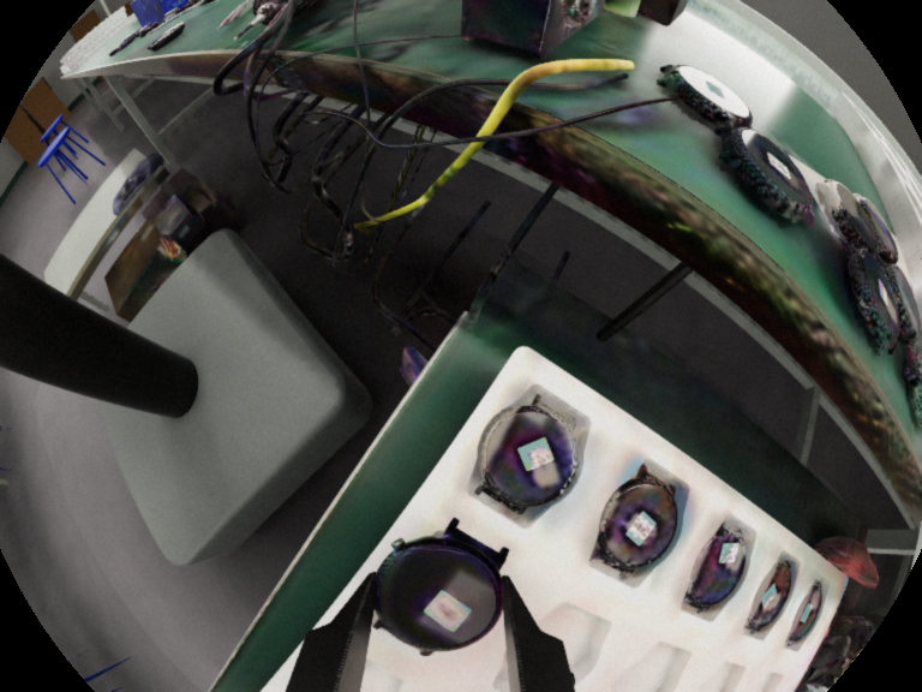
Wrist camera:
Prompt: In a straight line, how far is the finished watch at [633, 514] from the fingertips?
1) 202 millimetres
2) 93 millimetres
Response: 2)

